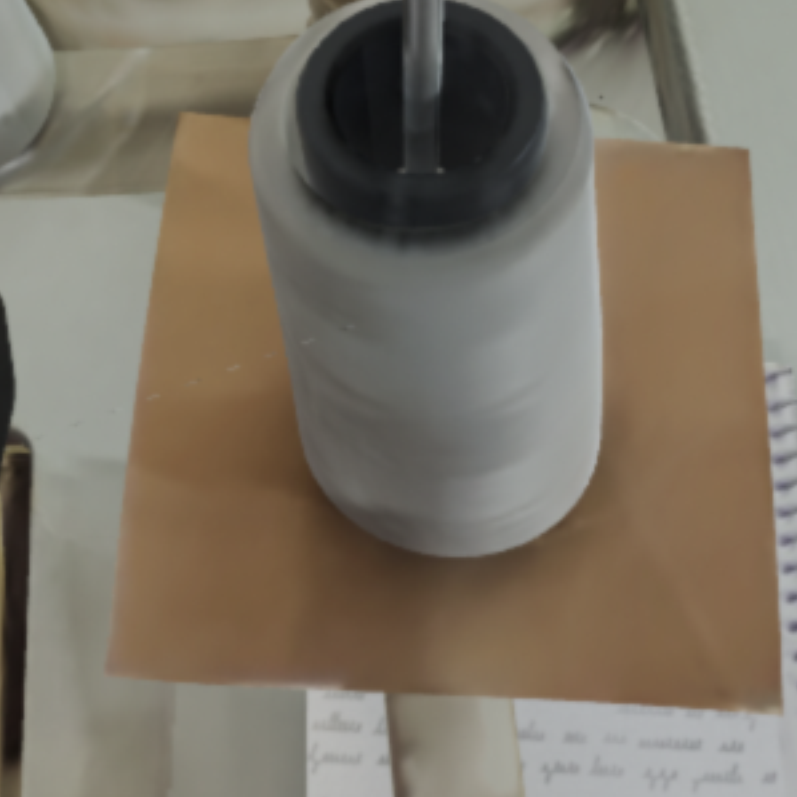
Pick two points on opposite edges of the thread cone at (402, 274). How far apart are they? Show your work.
Real span ≈ 4.4 cm
Edge pixels: (272, 280), (599, 266)
Span in the image = √((599 - 272)² + (280 - 266)²) = 327 px
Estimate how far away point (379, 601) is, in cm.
25.1
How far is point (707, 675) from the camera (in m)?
0.238
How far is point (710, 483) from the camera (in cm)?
25.1
